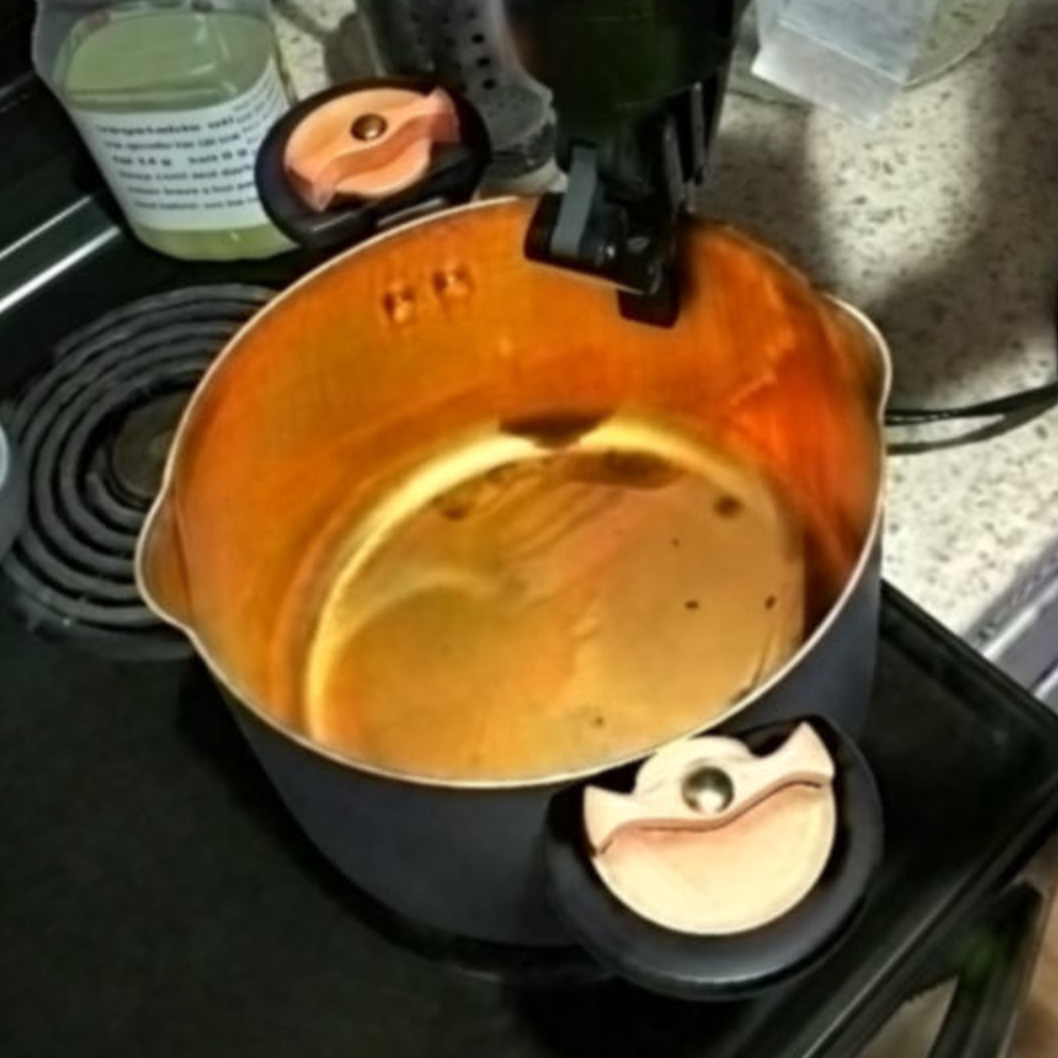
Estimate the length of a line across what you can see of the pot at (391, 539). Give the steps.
Real size ≈ 23.2 cm
Opposite edges: (178, 425), (875, 641)
Size in pixels = √((875 - 178)² + (641 - 425)²) = 730 px
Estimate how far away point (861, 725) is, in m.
0.519
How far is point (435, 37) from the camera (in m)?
0.771
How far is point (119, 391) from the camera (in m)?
0.736
